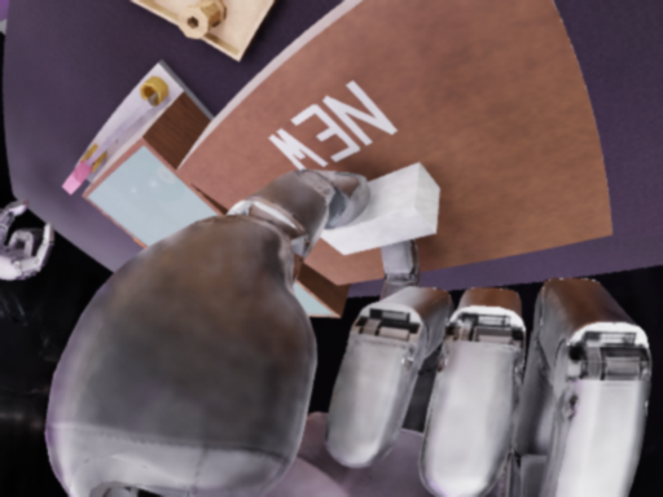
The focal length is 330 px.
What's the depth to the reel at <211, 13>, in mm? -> Relative to the camera, the reel at <211, 13> sits at a depth of 147 millimetres.
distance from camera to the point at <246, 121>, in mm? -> The camera is separated from the point at <246, 121> by 119 millimetres.
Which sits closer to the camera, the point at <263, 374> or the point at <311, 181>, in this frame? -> Between the point at <263, 374> and the point at <311, 181>, the one closer to the camera is the point at <263, 374>.
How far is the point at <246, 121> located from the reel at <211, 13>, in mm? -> The vector from the point at <246, 121> to the reel at <211, 13> has a length of 98 millimetres.
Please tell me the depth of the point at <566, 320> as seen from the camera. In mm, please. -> The image puts the point at <566, 320> at a depth of 44 millimetres.
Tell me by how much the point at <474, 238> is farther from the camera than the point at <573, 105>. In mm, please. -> Along the optical axis, the point at <474, 238> lies beyond the point at <573, 105> by 71 millimetres.
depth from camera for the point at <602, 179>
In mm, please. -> The camera is separated from the point at <602, 179> by 91 millimetres.
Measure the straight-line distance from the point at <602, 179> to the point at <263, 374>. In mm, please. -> The Euclidean distance from the point at <602, 179> to the point at <263, 374> measures 128 millimetres.
